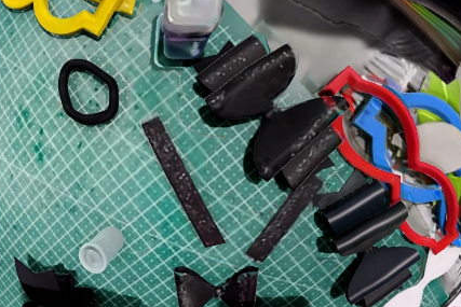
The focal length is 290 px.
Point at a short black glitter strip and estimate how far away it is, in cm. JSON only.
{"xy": [298, 199], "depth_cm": 15.2}
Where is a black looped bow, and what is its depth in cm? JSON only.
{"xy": [366, 223], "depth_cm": 13.8}
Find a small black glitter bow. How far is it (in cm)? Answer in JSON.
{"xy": [200, 291], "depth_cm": 15.1}
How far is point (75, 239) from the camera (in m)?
0.156
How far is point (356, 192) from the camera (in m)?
0.147
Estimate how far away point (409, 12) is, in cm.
14.0
